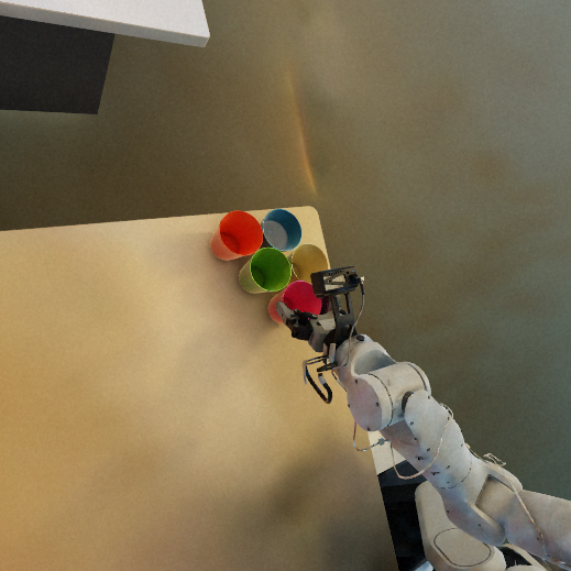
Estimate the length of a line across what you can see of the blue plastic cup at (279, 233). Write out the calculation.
Actual size ≈ 7.7 cm
Edge pixels: (279, 250), (281, 209)
Size in the image = √((281 - 279)² + (250 - 209)²) = 41 px
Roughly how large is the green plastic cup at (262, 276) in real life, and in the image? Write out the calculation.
Actual size ≈ 9.1 cm
Edge pixels: (248, 291), (284, 255)
Size in the image = √((284 - 248)² + (291 - 255)²) = 51 px
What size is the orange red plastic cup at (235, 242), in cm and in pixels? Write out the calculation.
Actual size ≈ 9.5 cm
Edge pixels: (226, 260), (250, 214)
Size in the image = √((250 - 226)² + (260 - 214)²) = 52 px
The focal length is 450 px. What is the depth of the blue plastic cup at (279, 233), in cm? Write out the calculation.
Distance from the camera = focal length · actual size / size in the image = 450 · 7.7 / 41 = 84.5 cm
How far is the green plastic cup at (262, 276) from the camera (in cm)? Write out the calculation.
Distance from the camera = focal length · actual size / size in the image = 450 · 9.1 / 51 = 80.3 cm
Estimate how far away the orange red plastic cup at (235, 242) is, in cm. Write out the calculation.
Distance from the camera = focal length · actual size / size in the image = 450 · 9.5 / 52 = 82.2 cm
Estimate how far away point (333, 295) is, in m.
0.661
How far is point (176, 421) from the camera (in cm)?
73.6
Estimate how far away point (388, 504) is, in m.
1.333
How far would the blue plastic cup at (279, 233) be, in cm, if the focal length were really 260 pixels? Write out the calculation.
Distance from the camera = focal length · actual size / size in the image = 260 · 7.7 / 41 = 48.8 cm
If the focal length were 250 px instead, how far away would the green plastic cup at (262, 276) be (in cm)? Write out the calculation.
Distance from the camera = focal length · actual size / size in the image = 250 · 9.1 / 51 = 44.6 cm
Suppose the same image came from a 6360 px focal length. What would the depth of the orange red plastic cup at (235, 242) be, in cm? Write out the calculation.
Distance from the camera = focal length · actual size / size in the image = 6360 · 9.5 / 52 = 1161.9 cm
